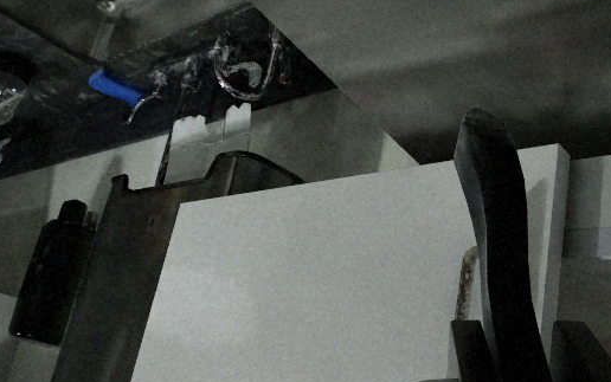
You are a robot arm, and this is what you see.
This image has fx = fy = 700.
Q: Estimate the distance that separates the spot at x=579, y=51 and the spray bottle at x=1, y=73. Measure in m. Answer in a sentence.
A: That's roughly 1.363 m.
Q: Estimate the distance that separates the spot at x=290, y=175 and the spot at x=585, y=172. Measure in m. Answer in a sentence.
A: That's roughly 0.539 m.
Q: Estimate the distance that separates the spot at x=33, y=104 and the spot at x=58, y=20. Measure in m. Answer in a sentence.
A: That's roughly 0.345 m.
Q: Estimate the distance that separates the spot at x=463, y=122 and the spot at x=399, y=370. Measure in m. Answer in a sentence.
A: That's roughly 0.305 m.
